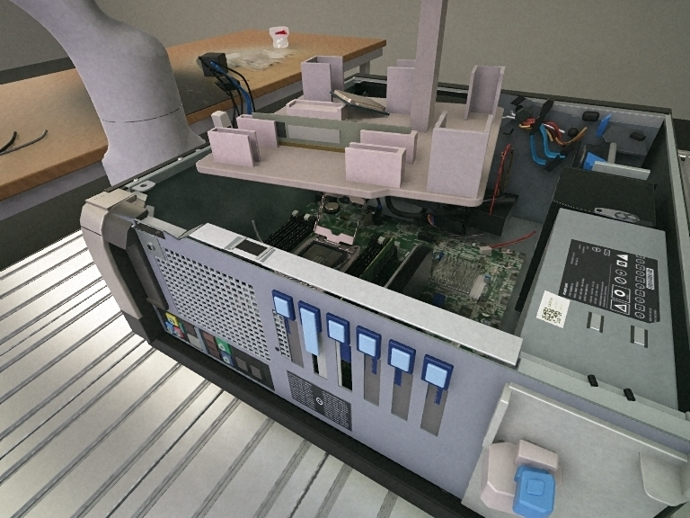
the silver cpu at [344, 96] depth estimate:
14.4 inches
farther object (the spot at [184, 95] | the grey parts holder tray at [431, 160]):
the spot at [184, 95]
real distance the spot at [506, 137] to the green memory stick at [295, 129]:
12.9 inches
